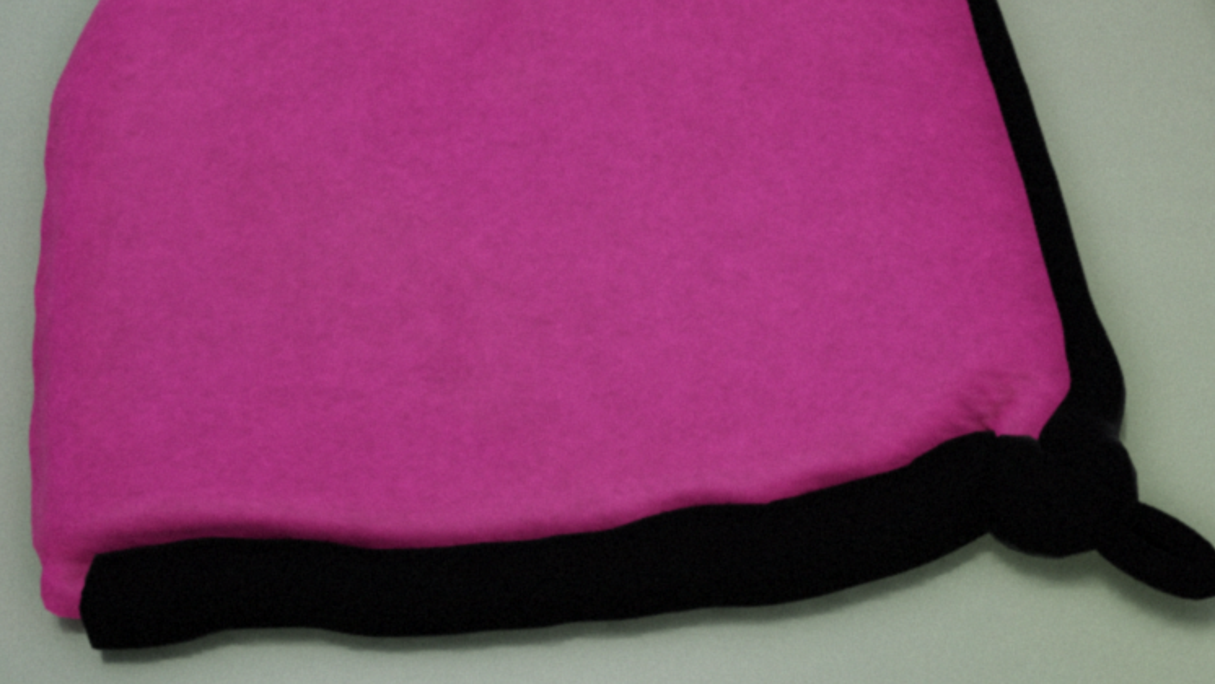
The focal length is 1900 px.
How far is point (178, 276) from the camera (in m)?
0.309
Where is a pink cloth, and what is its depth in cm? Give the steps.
Position in the image: (764, 259)
Endpoints: (40, 248), (1064, 203)
Span in the image = √((1064 − 40)² + (248 − 203)²) = 1025 px
Physical span ≈ 16.9 cm
Depth = focal length × physical span ÷ span in the image = 1900 × 16.9 ÷ 1025 = 31.3 cm
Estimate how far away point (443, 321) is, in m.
0.302
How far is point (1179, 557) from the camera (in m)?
0.271
